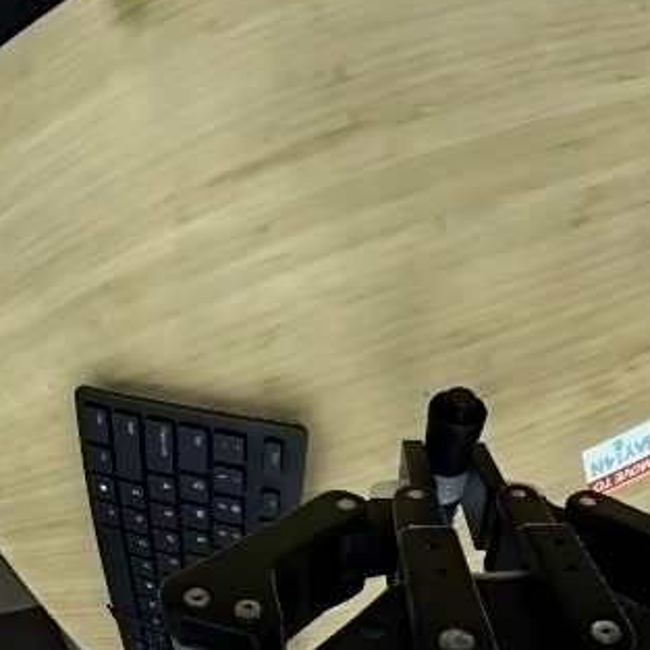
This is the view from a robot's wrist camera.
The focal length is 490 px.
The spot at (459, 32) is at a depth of 19.0 cm.
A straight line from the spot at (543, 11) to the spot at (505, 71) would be 4.0 cm long.
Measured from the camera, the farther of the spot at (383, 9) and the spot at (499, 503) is the spot at (383, 9).
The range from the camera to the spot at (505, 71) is 19.3 cm.
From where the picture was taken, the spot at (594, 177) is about 20.3 cm away.
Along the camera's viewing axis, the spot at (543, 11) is 18.2 cm out.
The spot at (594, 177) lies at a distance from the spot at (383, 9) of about 12.7 cm.
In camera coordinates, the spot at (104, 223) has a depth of 22.6 cm.
